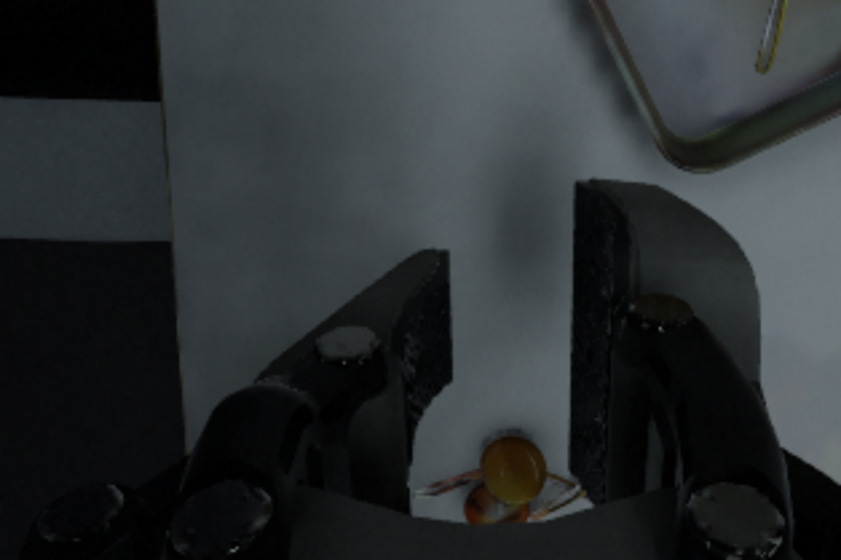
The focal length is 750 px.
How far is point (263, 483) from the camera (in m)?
0.07
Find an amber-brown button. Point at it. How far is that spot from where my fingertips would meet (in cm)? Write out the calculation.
Where the fingertips would meet: at (514, 273), depth ≈ 14.9 cm
Amber-brown button: at (512, 472), depth ≈ 21.2 cm
Forward = object depth - fingertip depth = 21.2 - 14.9 = 6.3 cm
Right of the fingertips ≈ -0.2 cm
Down from the fingertips ≈ 6.3 cm
Total distance = √(forward² + right² + down²) = √(6.3² + (-0.2)² + 6.3²) = 8.9 cm
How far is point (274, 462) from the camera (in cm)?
6.8
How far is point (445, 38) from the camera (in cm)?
17.6
